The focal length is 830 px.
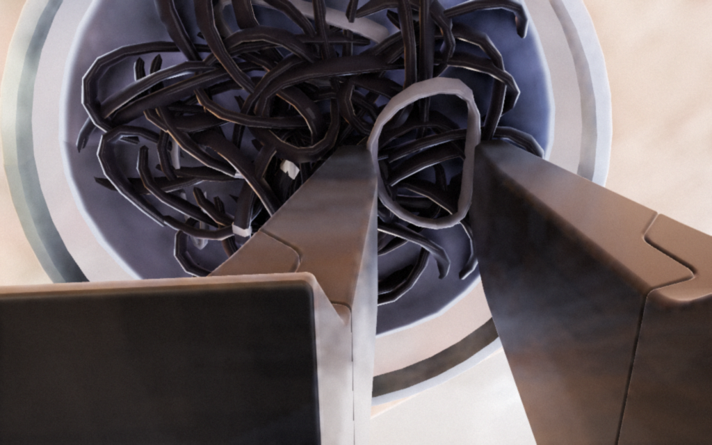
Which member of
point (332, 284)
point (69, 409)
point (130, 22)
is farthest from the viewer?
point (130, 22)

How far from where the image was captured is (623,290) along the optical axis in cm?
7.0

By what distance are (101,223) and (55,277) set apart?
1.1cm

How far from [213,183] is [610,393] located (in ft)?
0.206

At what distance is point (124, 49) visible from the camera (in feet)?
0.351

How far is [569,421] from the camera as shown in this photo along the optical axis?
0.278ft

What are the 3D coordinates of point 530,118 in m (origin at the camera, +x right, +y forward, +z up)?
(0.024, 0.115, 0.014)

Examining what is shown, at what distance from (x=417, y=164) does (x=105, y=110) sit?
0.137 ft

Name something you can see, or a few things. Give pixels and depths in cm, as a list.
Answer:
- small rubber ring (465, 201): 11.4 cm

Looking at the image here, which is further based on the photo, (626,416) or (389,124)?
(389,124)

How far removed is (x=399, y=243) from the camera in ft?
0.397

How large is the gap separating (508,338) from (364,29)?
4.3cm

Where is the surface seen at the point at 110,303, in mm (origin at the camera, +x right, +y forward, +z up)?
(-12, 40, -4)

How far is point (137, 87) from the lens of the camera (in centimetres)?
10.7

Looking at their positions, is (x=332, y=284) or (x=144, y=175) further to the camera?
(x=144, y=175)

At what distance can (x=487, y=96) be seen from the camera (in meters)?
0.113

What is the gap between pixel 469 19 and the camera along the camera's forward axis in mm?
110

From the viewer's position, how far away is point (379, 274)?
12.5 cm
